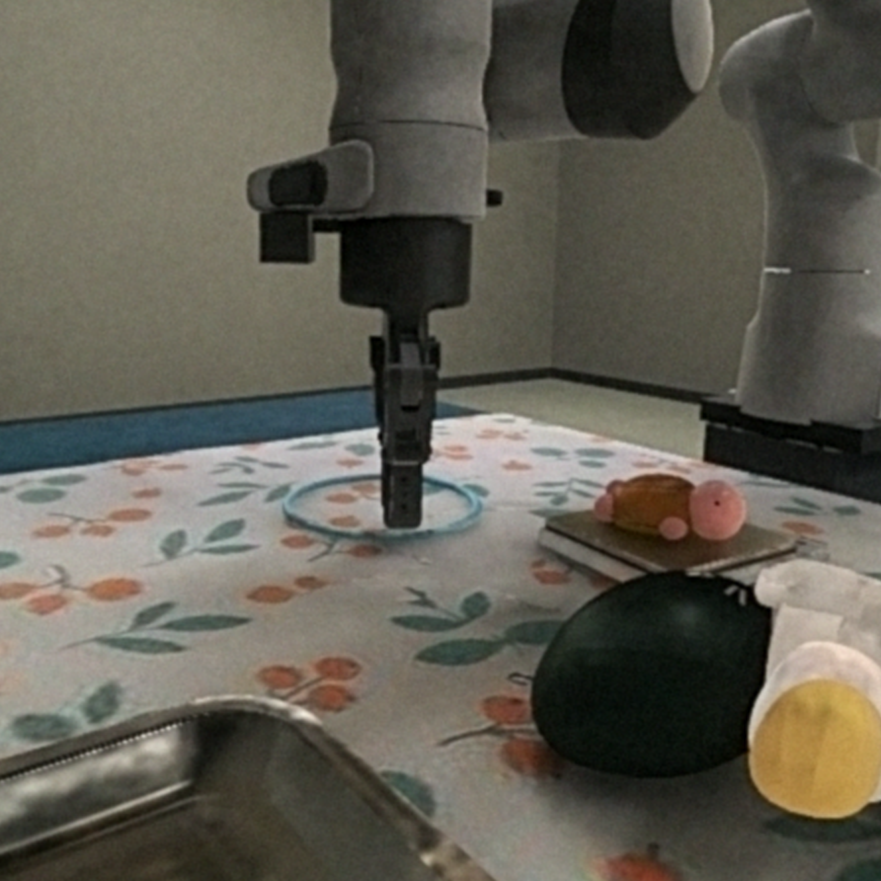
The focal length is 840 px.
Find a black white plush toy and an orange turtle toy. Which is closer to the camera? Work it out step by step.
Black white plush toy: at (660, 644), depth ~ 25.4 cm
Orange turtle toy: at (674, 508), depth ~ 45.2 cm
Compare the depths: 25.4 < 45.2
Answer: black white plush toy
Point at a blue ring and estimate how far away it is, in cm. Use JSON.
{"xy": [346, 532], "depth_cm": 50.0}
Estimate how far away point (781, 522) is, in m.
0.541
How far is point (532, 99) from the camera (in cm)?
47.2
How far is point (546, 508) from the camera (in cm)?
56.5
